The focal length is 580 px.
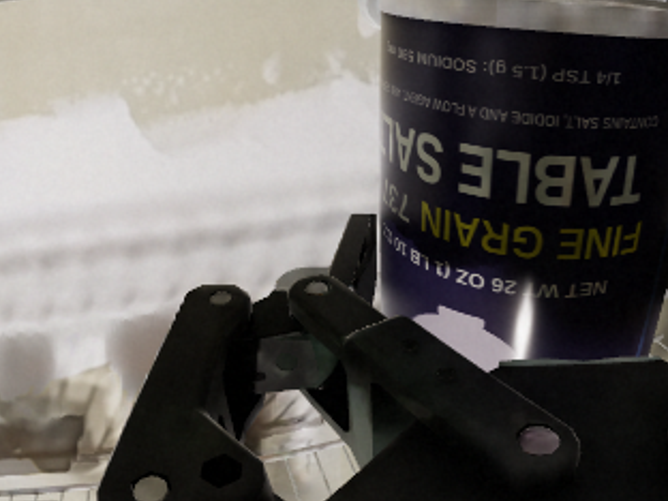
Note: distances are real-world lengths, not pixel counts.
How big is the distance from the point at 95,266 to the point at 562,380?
367 millimetres

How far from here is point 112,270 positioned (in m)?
0.395

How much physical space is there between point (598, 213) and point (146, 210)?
33.0cm

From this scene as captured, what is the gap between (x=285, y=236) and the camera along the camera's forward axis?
0.415 metres

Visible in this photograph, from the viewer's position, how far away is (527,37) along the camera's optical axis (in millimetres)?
95

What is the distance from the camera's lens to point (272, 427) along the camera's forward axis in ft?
1.612

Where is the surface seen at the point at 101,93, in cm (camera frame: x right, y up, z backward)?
(-15.2, 9.5, -34.1)

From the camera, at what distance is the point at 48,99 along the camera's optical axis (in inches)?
13.16

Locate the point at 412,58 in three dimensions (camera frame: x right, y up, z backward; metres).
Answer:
(0.016, 0.040, -0.114)

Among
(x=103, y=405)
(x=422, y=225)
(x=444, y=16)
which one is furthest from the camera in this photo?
(x=103, y=405)

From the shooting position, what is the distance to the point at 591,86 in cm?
9.6

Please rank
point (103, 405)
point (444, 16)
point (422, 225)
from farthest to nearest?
point (103, 405)
point (422, 225)
point (444, 16)

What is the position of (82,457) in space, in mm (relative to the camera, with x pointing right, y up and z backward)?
(-225, -187, -461)

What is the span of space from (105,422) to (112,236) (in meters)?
0.172

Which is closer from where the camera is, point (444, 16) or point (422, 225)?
point (444, 16)

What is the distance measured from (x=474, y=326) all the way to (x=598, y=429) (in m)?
0.053

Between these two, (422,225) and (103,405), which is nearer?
(422,225)

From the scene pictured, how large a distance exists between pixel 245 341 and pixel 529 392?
0.053 metres

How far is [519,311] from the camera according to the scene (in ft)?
0.400

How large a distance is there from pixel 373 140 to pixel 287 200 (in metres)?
0.074

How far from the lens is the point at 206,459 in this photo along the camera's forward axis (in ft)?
0.245

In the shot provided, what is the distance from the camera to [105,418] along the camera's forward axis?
0.449 metres
